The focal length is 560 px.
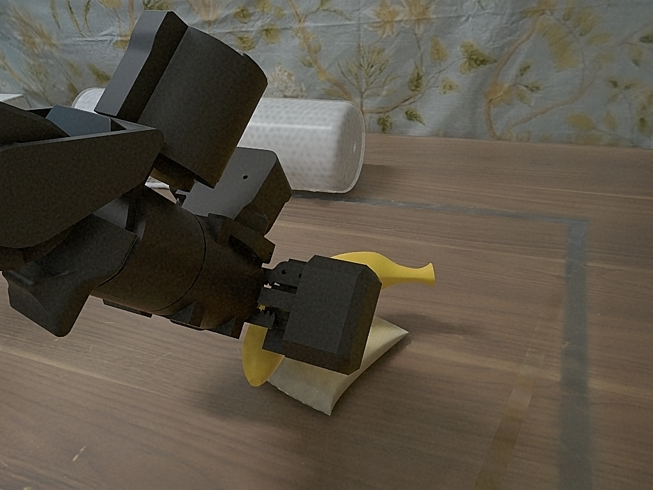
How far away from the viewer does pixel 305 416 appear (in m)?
0.40

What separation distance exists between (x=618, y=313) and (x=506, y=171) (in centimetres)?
32.4

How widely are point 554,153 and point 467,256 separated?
324 millimetres

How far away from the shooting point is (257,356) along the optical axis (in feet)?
1.21

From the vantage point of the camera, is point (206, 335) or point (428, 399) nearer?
point (428, 399)

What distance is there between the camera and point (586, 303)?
1.623ft

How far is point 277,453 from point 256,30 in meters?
0.74

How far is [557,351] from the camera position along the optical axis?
0.44 metres

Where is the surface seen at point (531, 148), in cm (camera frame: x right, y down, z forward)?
(30.3, -14.2, 82.6)

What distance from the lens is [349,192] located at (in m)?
0.74

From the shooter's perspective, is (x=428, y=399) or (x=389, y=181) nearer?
(x=428, y=399)

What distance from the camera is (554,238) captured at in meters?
0.60

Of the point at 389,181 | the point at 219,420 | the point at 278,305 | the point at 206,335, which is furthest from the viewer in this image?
the point at 389,181

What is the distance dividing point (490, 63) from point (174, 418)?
2.250 feet

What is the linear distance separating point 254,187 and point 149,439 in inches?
8.00

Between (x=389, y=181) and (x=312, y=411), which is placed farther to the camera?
(x=389, y=181)

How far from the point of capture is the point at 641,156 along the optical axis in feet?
2.53

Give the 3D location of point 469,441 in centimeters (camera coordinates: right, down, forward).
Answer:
(9.6, 13.2, 37.4)

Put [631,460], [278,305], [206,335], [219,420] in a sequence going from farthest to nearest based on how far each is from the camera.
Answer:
[206,335]
[219,420]
[631,460]
[278,305]

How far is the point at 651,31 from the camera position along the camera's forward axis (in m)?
0.76

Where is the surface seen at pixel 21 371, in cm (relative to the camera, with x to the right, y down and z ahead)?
(-25.7, 10.6, 47.1)

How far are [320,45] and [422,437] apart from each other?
69.6 cm

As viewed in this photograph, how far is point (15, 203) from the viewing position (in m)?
0.19
